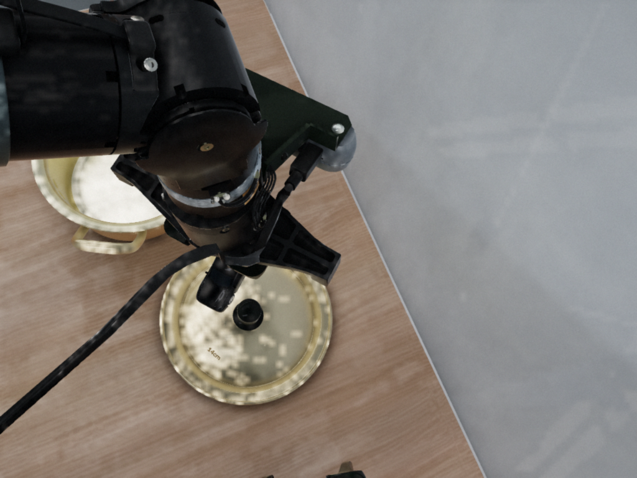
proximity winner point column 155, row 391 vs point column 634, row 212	point column 634, row 212
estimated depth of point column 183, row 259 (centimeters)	27
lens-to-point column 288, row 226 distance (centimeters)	40
